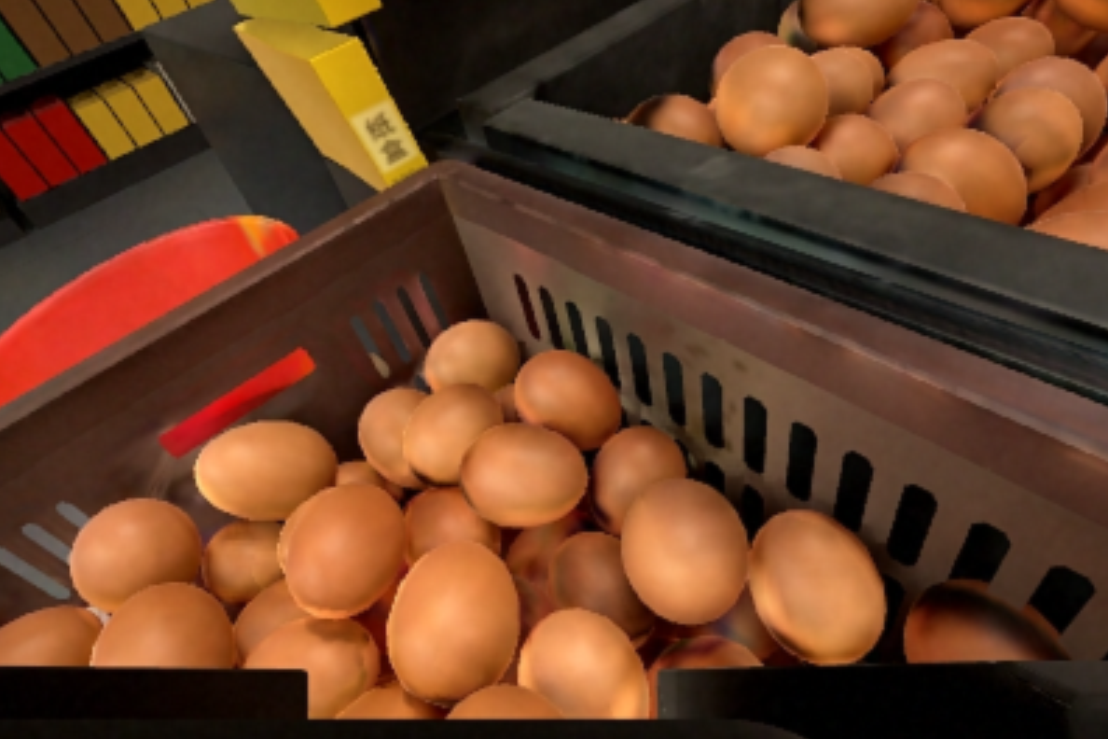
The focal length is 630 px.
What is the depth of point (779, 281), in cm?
18.6
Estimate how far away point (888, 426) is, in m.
0.17
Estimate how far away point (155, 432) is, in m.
0.26
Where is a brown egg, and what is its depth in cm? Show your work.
Location: (670, 527)
Opposite edges: (685, 479), (685, 624)
Apparent size = 624 - 479 = 145 px
Actual size ~ 4.6 cm
Distance from the camera = focal length * actual size / apparent size = 630 * 4.6 / 145 = 20.0 cm
